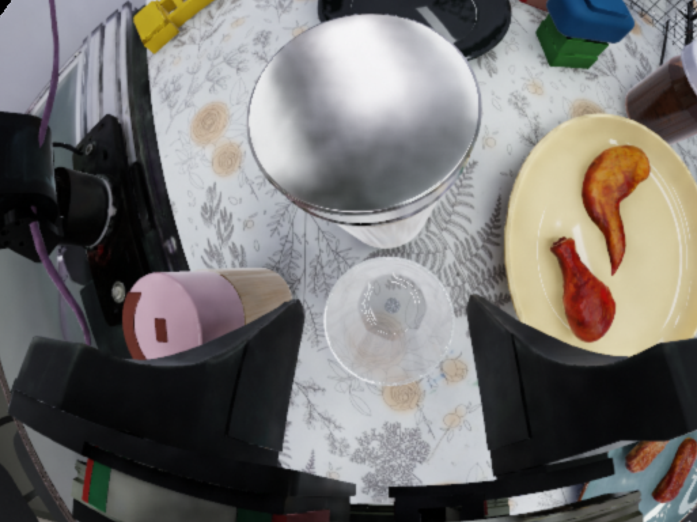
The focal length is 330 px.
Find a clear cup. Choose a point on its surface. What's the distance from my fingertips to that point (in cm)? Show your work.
Where the fingertips would meet: at (381, 293), depth ≈ 14.3 cm
Clear cup: at (368, 306), depth ≈ 21.1 cm
Forward = object depth − fingertip depth = 21.1 − 14.3 = 6.8 cm
Right of the fingertips ≈ -1.1 cm
Down from the fingertips ≈ 1.0 cm
Distance = √(forward² + right² + down²) = √(6.8² + (-1.1)² + 1.0²) = 7.0 cm
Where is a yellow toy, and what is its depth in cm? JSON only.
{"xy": [155, 37], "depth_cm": 19.0}
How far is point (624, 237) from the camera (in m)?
0.20
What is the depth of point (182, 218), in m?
0.22
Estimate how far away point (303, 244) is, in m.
0.22
